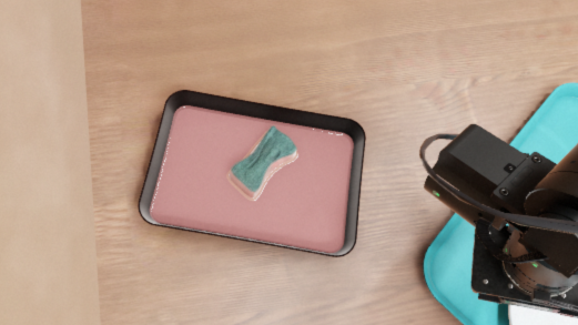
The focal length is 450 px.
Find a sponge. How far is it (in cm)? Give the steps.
Position in the image: (244, 175)
Edge pixels: (236, 189), (289, 136)
Size in the image = √((289 - 236)² + (189 - 136)²) = 75 px
True size ≈ 9.9 cm
Distance from the camera = focal length · true size / size in the image = 450 · 9.9 / 75 = 59.4 cm
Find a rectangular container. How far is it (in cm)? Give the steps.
Position in the image: (194, 139)
Edge pixels: (151, 154), (360, 190)
Size in the image = √((360 - 151)² + (190 - 154)²) = 212 px
True size ≈ 27.2 cm
Distance from the camera = focal length · true size / size in the image = 450 · 27.2 / 212 = 57.7 cm
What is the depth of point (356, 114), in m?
0.656
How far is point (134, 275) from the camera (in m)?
0.559
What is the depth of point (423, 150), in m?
0.336
